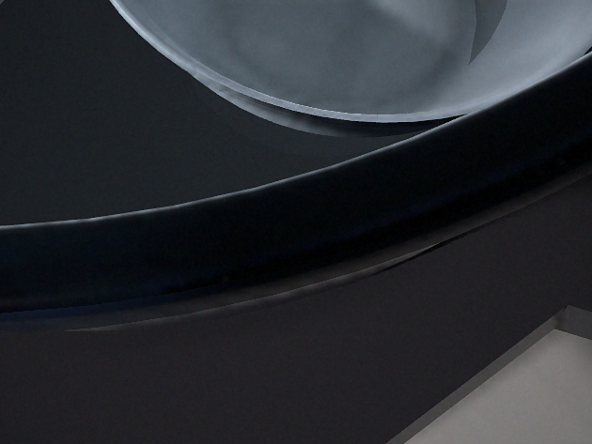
[INFO] viewer distance to pixel (469, 422): 120cm
[INFO] distance camera to pixel (168, 393): 51cm
[INFO] pixel (231, 211) camera depth: 32cm
[INFO] Euclidean distance pixel (569, 155) to pixel (422, 261): 20cm
[INFO] pixel (422, 261) distance from lens: 52cm
[INFO] pixel (568, 297) distance to camera: 52cm
[INFO] measured distance pixel (168, 393) to pixel (469, 422): 71cm
[INFO] pixel (193, 226) camera distance: 32cm
